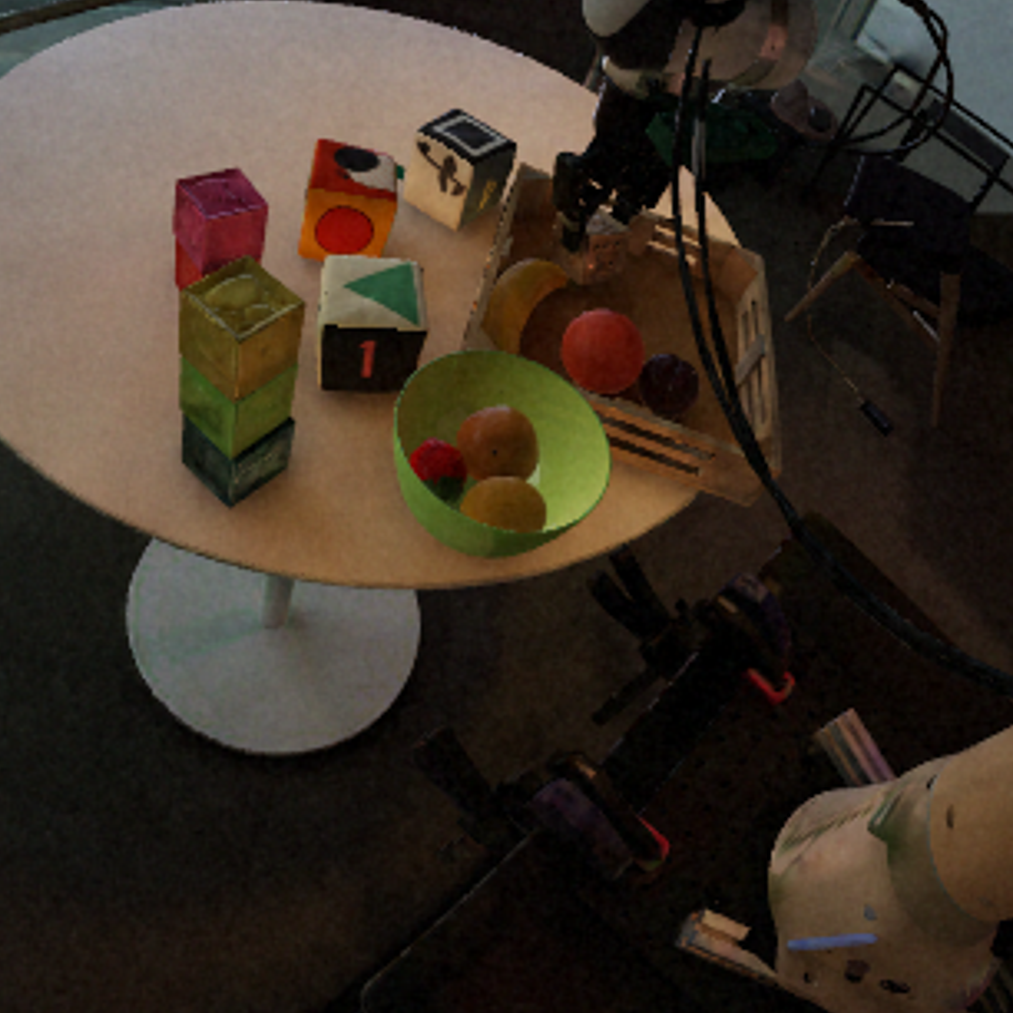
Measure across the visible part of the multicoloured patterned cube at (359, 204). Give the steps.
Real size: about 8.0 cm
Edge pixels: (305, 197), (396, 210)
Apparent size = sqrt((396 - 305)^2 + (210 - 197)^2) = 92 px
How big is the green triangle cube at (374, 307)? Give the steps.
Real size: about 10.4 cm
Edge pixels: (374, 258), (374, 393)
Apparent size = 393 - 258 = 135 px
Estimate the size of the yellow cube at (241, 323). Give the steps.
Real size: about 7.5 cm
Edge pixels: (195, 370), (281, 284)
Apparent size = sqrt((281 - 195)^2 + (370 - 284)^2) = 122 px
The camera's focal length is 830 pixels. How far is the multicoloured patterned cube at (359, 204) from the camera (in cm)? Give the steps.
Depth = focal length * real size / apparent size = 830 * 8.0 / 92 = 72.2 cm
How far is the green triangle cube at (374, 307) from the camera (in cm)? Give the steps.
Depth = focal length * real size / apparent size = 830 * 10.4 / 135 = 63.9 cm
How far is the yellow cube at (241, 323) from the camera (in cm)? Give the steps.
Depth = focal length * real size / apparent size = 830 * 7.5 / 122 = 51.0 cm
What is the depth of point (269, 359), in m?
0.498
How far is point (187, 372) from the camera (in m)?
0.517
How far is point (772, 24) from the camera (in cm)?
49.2
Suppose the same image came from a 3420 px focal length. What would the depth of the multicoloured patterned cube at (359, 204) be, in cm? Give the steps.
Depth = focal length * real size / apparent size = 3420 * 8.0 / 92 = 297.4 cm
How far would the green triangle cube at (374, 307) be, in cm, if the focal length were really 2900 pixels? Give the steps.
Depth = focal length * real size / apparent size = 2900 * 10.4 / 135 = 223.4 cm
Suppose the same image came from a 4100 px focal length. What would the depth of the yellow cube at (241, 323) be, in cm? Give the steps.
Depth = focal length * real size / apparent size = 4100 * 7.5 / 122 = 252.0 cm
